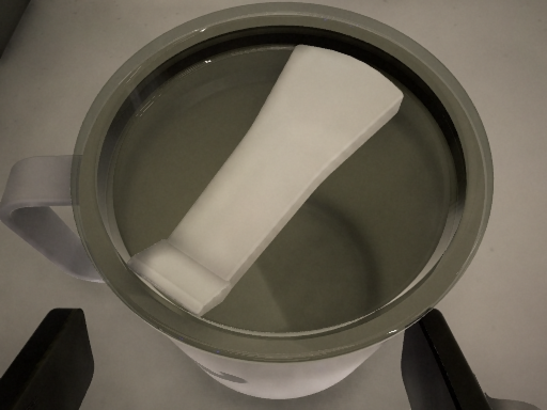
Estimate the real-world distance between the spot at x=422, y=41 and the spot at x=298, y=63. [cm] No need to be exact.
~17 cm
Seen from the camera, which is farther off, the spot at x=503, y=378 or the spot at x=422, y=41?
the spot at x=422, y=41
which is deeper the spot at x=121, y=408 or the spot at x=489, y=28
the spot at x=489, y=28
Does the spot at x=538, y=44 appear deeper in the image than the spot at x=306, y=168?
yes
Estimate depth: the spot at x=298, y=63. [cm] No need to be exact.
~11 cm
